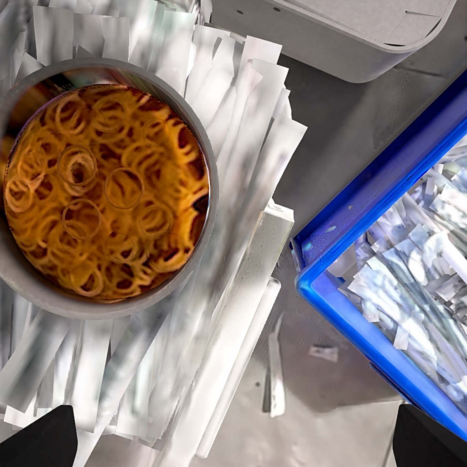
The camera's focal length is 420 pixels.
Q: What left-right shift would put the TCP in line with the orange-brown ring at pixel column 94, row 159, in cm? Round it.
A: 7cm left
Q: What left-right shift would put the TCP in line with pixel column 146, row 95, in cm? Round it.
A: 5cm left
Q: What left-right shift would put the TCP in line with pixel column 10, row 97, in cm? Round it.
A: 12cm left
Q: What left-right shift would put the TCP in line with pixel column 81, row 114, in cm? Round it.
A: 8cm left
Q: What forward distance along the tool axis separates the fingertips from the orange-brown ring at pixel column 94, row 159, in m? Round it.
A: 0.13m
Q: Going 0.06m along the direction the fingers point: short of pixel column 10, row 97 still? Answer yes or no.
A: yes
